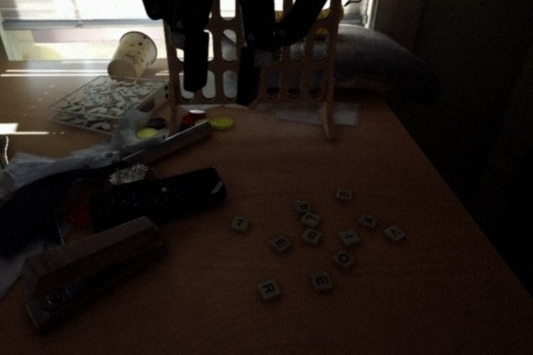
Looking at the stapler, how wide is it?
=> 60 millimetres
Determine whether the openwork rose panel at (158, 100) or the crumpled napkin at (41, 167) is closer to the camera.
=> the crumpled napkin
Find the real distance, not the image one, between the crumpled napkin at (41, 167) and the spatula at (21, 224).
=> 86 millimetres
